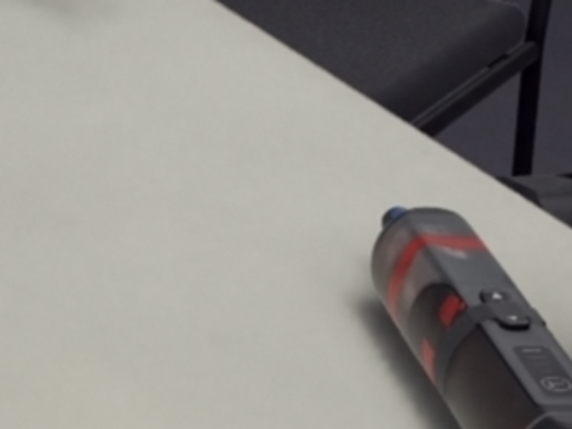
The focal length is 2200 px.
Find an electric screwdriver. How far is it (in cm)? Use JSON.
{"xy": [498, 331], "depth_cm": 59.0}
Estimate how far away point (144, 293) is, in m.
0.670
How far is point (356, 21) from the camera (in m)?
2.077
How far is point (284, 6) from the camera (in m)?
2.102
